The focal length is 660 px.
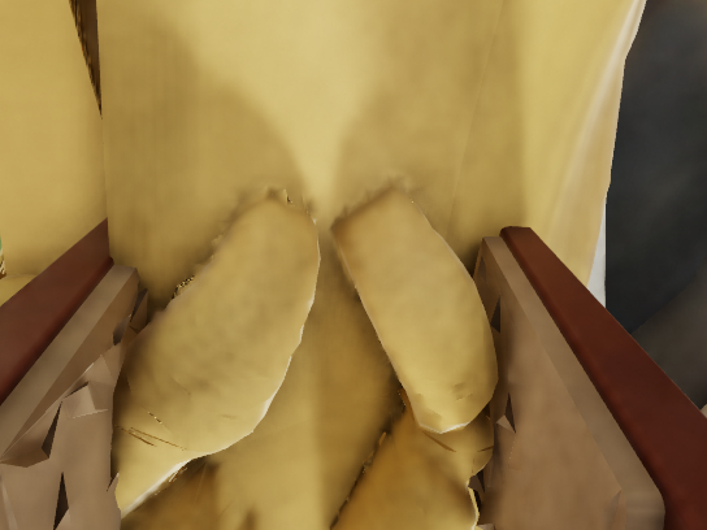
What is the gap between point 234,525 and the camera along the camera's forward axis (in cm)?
6.0

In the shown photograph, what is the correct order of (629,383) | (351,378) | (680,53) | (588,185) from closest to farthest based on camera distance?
1. (629,383)
2. (351,378)
3. (588,185)
4. (680,53)

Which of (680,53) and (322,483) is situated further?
(680,53)

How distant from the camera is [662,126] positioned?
133mm

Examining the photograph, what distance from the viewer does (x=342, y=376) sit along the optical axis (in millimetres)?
63

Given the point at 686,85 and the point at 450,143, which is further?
the point at 686,85

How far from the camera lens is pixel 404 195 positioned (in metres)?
0.06

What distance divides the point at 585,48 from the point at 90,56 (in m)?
0.05

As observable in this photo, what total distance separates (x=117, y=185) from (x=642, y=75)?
0.373 ft

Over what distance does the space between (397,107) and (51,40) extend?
0.04 meters

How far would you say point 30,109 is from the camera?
71 millimetres

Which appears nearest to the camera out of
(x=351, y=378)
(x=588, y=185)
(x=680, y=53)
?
(x=351, y=378)

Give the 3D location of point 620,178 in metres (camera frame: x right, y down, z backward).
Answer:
(0.056, -0.018, -0.139)

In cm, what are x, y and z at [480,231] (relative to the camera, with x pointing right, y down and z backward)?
(1.3, -0.3, -6.7)

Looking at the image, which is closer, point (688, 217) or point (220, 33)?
point (220, 33)

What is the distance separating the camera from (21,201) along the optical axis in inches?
2.89

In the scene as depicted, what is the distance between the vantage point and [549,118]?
0.212ft

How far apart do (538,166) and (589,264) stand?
31 mm

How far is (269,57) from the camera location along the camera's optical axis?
49 millimetres

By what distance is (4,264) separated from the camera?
7.8cm

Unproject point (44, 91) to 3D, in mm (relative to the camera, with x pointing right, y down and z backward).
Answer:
(-33, -18, -70)

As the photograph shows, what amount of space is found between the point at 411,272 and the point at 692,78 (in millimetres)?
105
